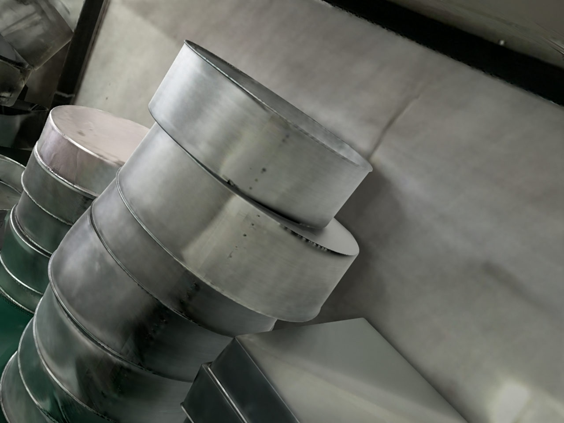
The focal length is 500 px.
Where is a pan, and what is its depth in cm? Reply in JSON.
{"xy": [291, 142], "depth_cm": 46.3}
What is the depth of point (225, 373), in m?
0.454
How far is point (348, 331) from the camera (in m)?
0.570
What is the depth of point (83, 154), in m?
0.686
